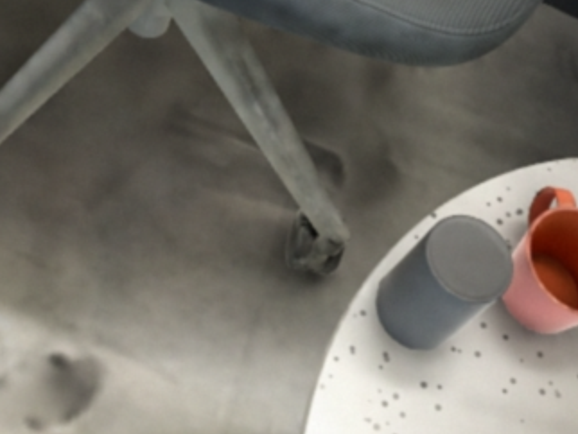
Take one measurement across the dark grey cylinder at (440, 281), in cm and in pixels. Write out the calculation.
Physical size ≈ 4.1 cm
Endpoints: (410, 251), (476, 317)
Size in the image = sqrt((476 - 410)^2 + (317 - 251)^2) = 93 px
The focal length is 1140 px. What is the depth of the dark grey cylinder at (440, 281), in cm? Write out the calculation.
Depth = focal length * physical size / size in the image = 1140 * 4.1 / 93 = 50.3 cm
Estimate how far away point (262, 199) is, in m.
1.201
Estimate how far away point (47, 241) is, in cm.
109.8
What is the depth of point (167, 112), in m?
1.203
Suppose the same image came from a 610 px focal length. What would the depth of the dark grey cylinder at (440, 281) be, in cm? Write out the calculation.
Depth = focal length * physical size / size in the image = 610 * 4.1 / 93 = 26.9 cm
